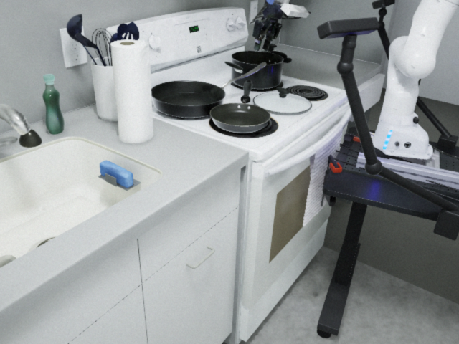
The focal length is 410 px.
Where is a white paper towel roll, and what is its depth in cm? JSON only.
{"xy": [133, 117], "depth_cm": 120.7}
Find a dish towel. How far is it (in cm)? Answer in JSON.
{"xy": [315, 188], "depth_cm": 157.6}
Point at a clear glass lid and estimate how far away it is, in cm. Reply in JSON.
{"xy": [291, 102], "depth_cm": 157.9}
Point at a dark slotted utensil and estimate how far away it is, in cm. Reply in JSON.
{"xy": [124, 28], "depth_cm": 126.4}
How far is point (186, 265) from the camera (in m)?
1.191
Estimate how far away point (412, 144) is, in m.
1.488
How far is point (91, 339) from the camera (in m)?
0.939
